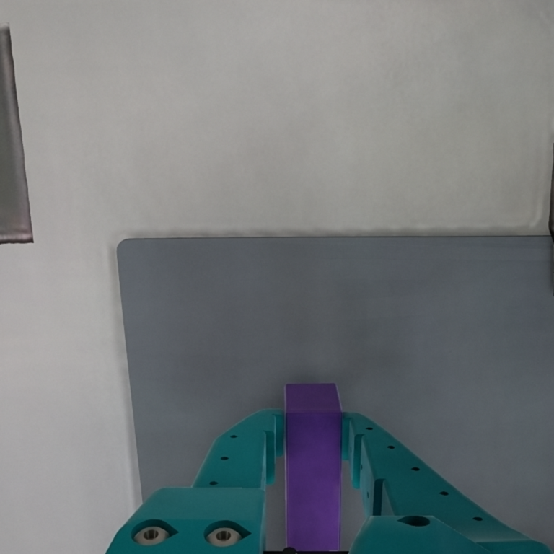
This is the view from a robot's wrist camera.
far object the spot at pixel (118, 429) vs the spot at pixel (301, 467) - the spot at pixel (118, 429)
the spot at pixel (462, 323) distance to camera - 183 mm
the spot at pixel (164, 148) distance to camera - 172 mm
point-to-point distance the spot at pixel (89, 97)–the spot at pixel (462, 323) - 121 mm
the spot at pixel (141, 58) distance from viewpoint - 167 mm
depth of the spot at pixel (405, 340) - 185 mm
